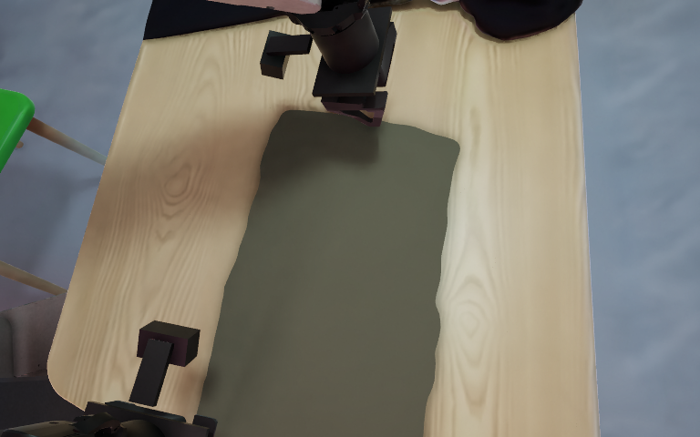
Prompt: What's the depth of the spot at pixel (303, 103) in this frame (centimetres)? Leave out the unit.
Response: 58.3

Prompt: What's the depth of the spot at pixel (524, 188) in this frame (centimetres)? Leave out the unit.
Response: 53.0

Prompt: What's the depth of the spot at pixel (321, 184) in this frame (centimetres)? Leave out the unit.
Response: 53.4

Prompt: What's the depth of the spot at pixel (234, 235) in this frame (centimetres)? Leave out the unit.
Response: 53.3

